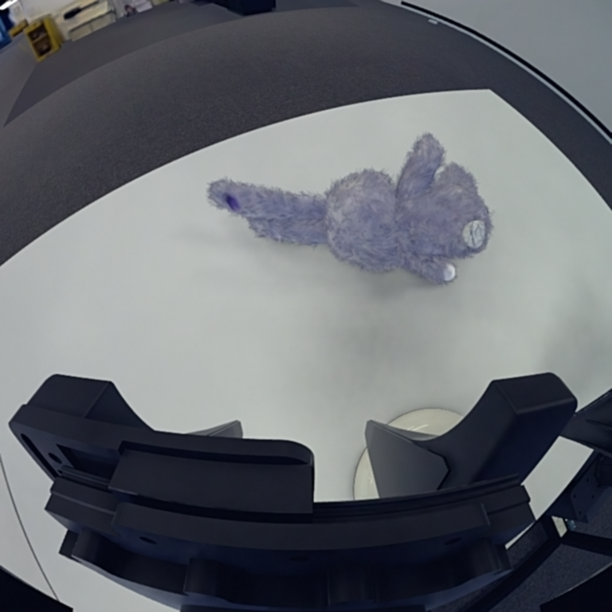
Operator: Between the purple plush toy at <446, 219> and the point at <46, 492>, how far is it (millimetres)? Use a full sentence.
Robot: The straight-line distance between the point at <46, 492> and the purple plush toy at <446, 219> is 637mm.
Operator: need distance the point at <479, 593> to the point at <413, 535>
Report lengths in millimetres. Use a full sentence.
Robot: The point at <413, 535> lies at a distance from the point at <479, 593> of about 1510mm.
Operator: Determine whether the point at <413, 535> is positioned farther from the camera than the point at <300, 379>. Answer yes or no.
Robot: No.
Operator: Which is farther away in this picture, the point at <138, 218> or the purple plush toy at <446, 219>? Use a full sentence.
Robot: Given the point at <138, 218> and the purple plush toy at <446, 219>, the farther one from the lens is the point at <138, 218>.
